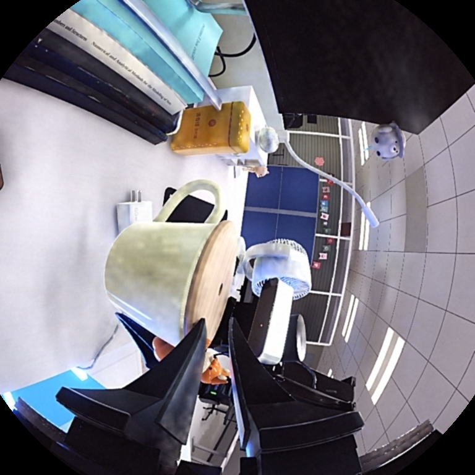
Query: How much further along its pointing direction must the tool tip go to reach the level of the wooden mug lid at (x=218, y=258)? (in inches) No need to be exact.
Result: 1 inch
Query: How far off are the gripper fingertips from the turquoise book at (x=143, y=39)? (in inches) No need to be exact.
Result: 9 inches
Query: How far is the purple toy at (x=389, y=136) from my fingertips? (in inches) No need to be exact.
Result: 15 inches
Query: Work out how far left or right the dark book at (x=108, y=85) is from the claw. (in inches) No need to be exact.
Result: 5 inches left
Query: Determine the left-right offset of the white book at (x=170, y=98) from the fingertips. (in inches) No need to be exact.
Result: 3 inches left
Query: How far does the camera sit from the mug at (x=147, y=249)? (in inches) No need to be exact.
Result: 4 inches
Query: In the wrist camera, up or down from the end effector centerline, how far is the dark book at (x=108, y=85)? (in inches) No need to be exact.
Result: 7 inches up
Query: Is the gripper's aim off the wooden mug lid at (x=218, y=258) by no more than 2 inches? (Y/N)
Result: Y
